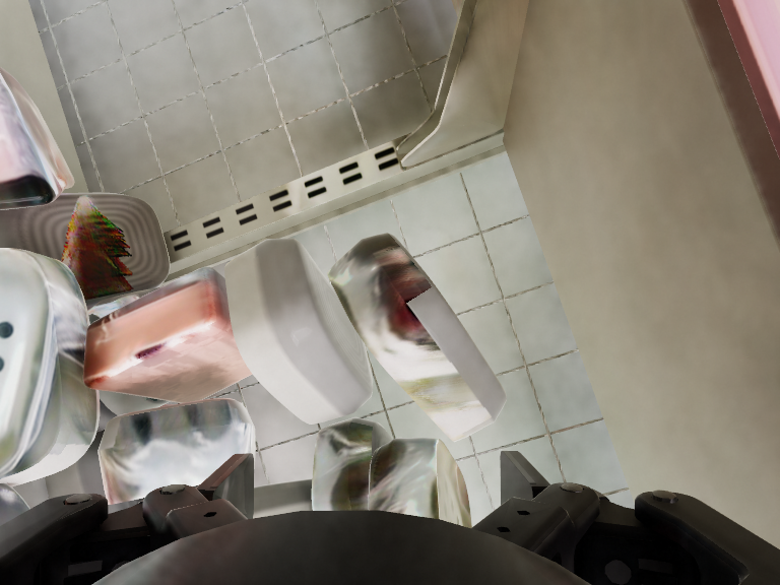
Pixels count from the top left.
Query: How far do the fingertips need to slide left or right to match up with the white dish located at (282, 323)? Reply in plain English.
Result: Should be 5.1 centimetres to the left.
Query: How far is the surface at (56, 495) from where the fingertips are? Reply in plain English.
Result: 28.7 centimetres away.
Query: With 5 centimetres more along my pointing direction, would I still be short of the white dish located at (282, 323)? True or false?
Result: True.
